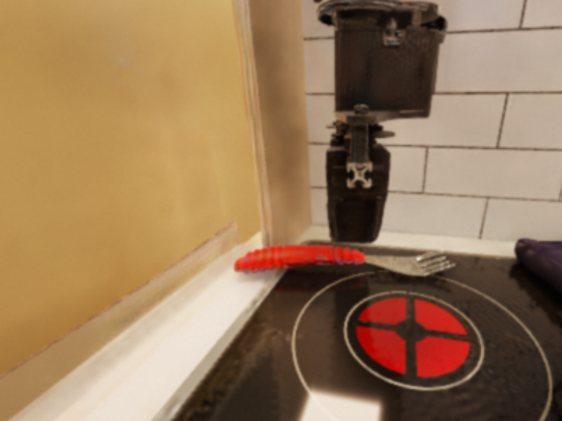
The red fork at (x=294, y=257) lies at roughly 176 mm from the camera.
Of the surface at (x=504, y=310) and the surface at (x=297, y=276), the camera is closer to the surface at (x=504, y=310).
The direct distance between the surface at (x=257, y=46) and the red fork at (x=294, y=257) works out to 121 mm.
